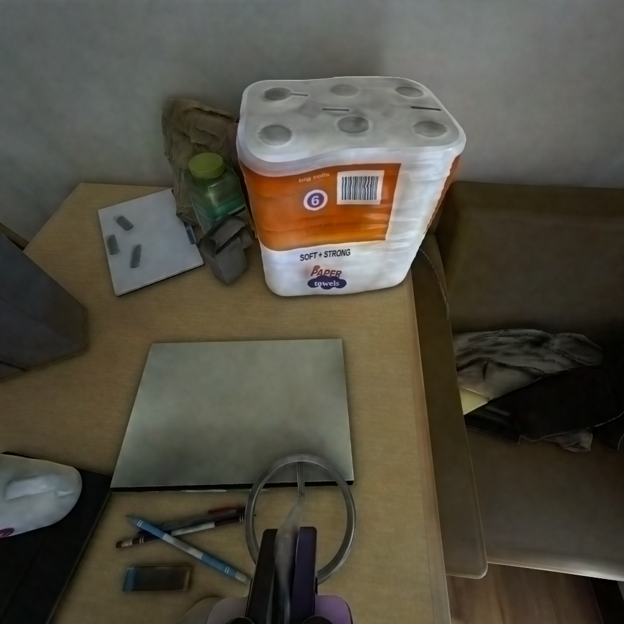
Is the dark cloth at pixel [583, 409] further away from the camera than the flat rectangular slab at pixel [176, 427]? yes
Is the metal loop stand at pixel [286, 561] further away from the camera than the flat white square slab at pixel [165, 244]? no
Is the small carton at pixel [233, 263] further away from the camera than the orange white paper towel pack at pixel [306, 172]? yes
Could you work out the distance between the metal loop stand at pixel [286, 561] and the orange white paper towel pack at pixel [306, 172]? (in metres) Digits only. 0.380
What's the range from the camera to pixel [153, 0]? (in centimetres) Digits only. 47.9
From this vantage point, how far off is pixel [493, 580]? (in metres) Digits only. 0.938
